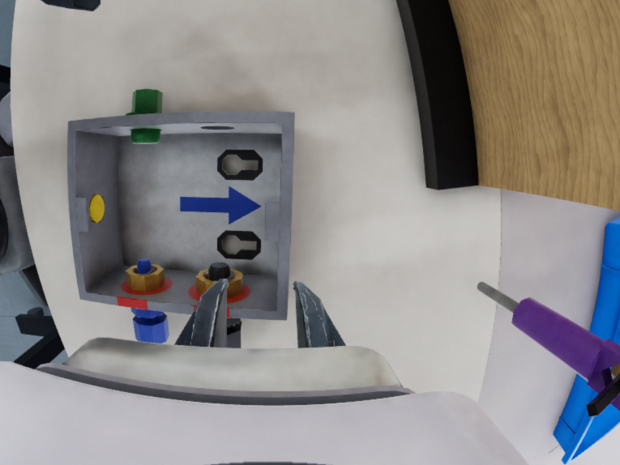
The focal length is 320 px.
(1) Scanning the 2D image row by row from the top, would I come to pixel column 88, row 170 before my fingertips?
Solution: Yep.
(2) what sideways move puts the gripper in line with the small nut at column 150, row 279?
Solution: 6.7 centimetres to the left, roughly.
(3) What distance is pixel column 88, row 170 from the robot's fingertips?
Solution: Looks like 12.3 centimetres.
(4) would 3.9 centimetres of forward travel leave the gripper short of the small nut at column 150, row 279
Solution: nope
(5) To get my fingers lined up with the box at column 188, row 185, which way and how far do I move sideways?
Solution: 5.0 centimetres to the left, approximately.
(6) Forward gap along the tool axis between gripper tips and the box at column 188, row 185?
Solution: 8.5 centimetres or so.
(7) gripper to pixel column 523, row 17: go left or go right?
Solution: My answer: right.
